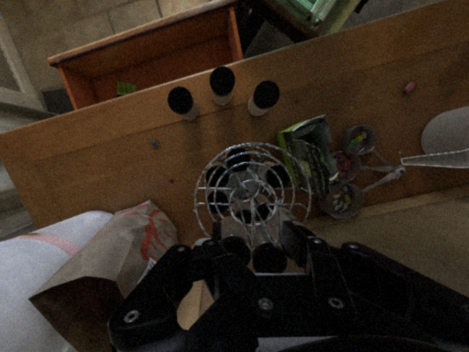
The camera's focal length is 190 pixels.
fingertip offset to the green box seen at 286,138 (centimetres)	right: 10.7, up: 9.2 and forward: 22.7
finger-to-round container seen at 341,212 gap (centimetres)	39.4
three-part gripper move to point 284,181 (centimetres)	right: 9.3, up: 1.3 and forward: 18.4
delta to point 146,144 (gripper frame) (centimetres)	left: 19.8, up: 8.3 and forward: 29.2
